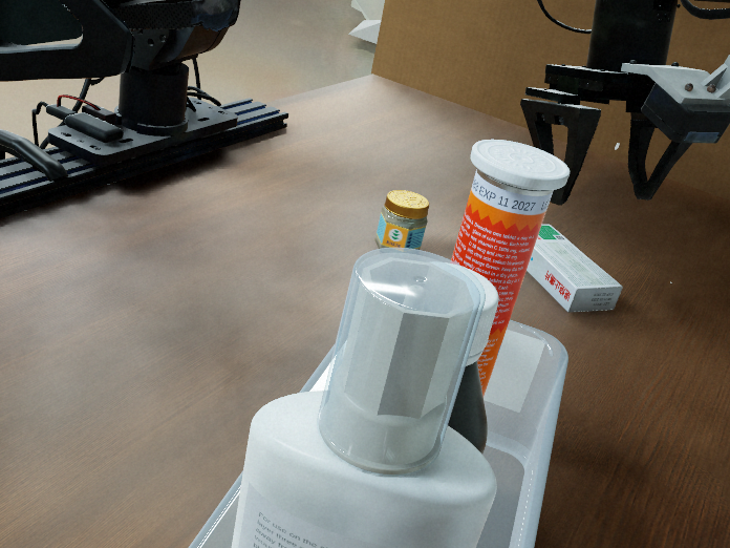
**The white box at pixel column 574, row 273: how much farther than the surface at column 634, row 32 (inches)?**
about 5.7 inches

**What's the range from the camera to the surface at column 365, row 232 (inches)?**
about 29.8 inches

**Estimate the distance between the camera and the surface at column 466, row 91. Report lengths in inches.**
about 47.3 inches

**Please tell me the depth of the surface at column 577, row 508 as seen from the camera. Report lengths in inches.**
about 18.9 inches

